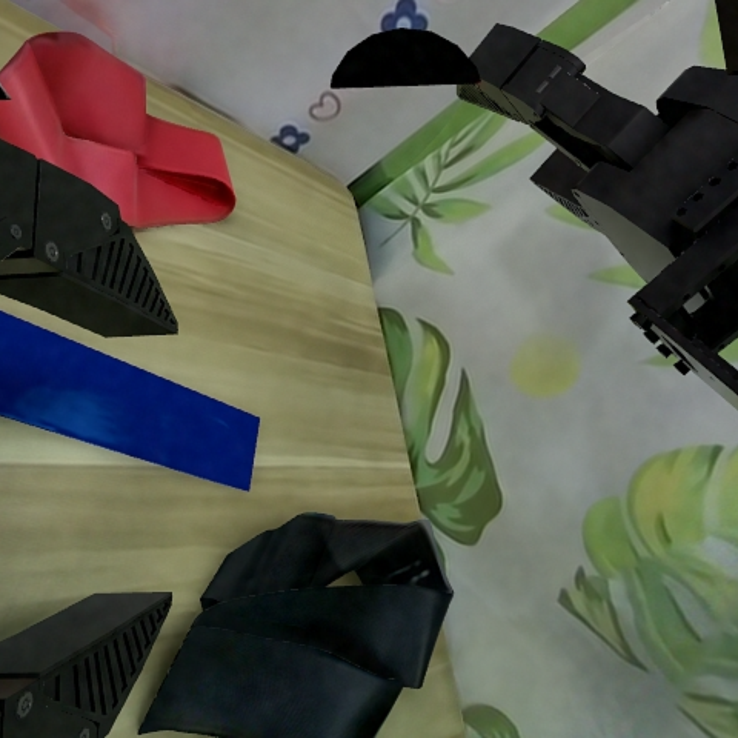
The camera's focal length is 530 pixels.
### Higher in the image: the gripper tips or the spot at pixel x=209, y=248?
In the image, the spot at pixel x=209, y=248 appears higher than the gripper tips.

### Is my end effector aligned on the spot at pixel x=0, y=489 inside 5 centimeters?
no

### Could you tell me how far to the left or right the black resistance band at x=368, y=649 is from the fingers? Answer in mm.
Should be 73 millimeters right.

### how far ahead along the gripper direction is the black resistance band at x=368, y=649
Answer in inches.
Close to 4.6 inches.

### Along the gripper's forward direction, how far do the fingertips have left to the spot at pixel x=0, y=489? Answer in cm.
2.5 centimeters in the pointing direction.

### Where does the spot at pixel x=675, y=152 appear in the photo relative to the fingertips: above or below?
In the photo, the spot at pixel x=675, y=152 is above the fingertips.

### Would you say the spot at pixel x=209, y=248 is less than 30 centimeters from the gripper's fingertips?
yes

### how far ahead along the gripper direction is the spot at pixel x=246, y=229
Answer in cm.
That'd be 17.9 centimeters.

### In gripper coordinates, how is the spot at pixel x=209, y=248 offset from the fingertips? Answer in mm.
It's 39 millimeters left, 143 millimeters up and 147 millimeters forward in the gripper's frame.

